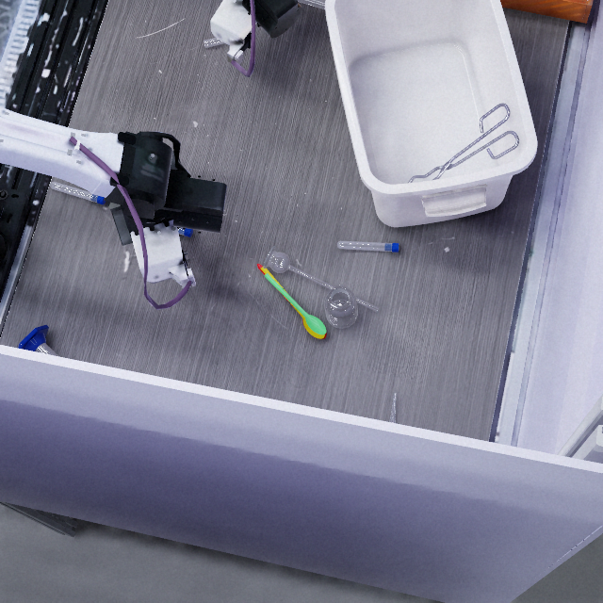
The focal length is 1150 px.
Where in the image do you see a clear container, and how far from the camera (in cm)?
(343,310), 154.7 cm

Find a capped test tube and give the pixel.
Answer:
(94, 198)

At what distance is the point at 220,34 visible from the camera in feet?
5.394

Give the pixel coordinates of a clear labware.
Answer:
(280, 259)

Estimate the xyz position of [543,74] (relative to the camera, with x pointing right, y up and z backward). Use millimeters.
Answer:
(358, 336, -1708)

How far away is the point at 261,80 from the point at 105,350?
47.2 centimetres

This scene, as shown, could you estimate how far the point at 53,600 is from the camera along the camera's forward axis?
7.413 feet

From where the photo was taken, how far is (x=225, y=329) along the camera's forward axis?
1614 mm

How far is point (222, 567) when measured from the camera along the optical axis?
2.258m

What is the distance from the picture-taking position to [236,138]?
5.606ft

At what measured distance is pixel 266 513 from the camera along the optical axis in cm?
107.0

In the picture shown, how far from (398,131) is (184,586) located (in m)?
1.050

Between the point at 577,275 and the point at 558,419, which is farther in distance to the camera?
the point at 577,275

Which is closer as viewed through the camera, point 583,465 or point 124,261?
point 583,465

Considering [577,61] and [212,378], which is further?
[577,61]

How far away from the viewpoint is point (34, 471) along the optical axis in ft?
3.878

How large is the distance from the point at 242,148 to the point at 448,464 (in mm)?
1099

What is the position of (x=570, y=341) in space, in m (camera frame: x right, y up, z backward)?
(0.278, -0.041, -1.189)

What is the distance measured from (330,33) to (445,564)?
75.3cm

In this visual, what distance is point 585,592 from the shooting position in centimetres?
219.7
